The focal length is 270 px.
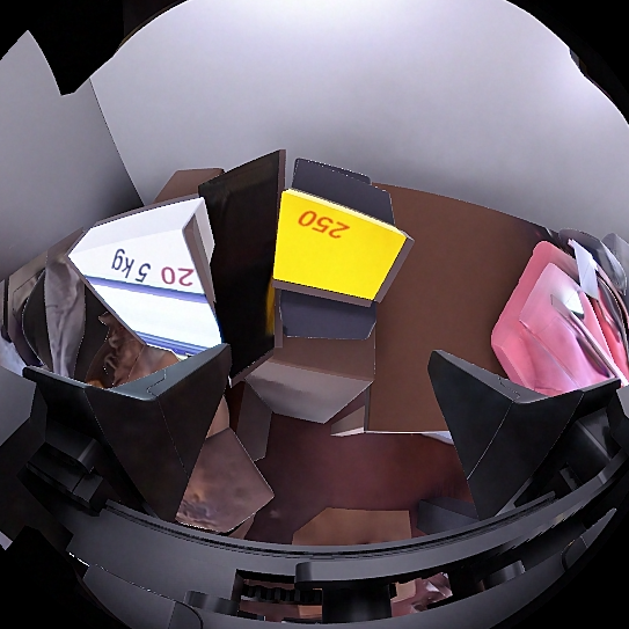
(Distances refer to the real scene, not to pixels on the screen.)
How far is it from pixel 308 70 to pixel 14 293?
4.156ft

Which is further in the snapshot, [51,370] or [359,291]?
[51,370]

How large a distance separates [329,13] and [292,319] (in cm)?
110.1

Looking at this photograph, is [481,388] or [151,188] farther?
[151,188]

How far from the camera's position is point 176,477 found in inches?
2.50

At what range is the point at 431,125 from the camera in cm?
96.7

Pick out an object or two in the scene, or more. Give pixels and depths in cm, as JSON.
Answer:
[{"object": "white box", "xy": [134, 280], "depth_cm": 22.0}, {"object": "yellow box", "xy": [321, 261], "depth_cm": 28.6}]

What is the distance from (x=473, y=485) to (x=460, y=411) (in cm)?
2.9

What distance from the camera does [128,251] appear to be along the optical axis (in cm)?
18.6

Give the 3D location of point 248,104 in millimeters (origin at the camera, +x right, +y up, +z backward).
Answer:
(-266, 871, -844)

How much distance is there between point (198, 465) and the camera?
0.320 m

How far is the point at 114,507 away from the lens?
0.034 meters

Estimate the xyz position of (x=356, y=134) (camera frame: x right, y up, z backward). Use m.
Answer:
(0.202, 0.824, -1.027)

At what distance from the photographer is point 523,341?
0.419m

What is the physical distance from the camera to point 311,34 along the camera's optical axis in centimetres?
58.9

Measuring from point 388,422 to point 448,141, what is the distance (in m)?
1.346

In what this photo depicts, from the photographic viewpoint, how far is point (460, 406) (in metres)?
0.084

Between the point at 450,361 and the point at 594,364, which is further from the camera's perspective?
the point at 594,364
